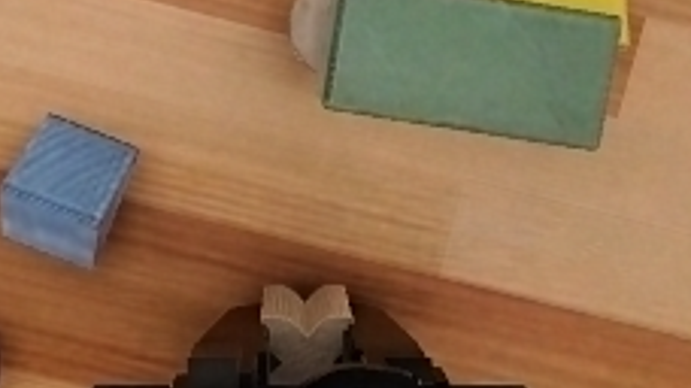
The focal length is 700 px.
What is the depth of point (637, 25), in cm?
20.8
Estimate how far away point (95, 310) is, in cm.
21.2
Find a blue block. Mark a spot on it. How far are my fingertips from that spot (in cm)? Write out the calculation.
Where the fingertips would meet: at (305, 335), depth ≈ 20.1 cm
Blue block: at (68, 210), depth ≈ 19.0 cm
Forward = object depth - fingertip depth = 19.0 - 20.1 = -1.1 cm
Right of the fingertips ≈ -6.4 cm
Down from the fingertips ≈ -3.8 cm
Straight-line distance = √(forward² + right² + down²) = √((-1.1)² + (-6.4)² + (-3.8)²) = 7.5 cm
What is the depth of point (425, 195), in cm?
21.1
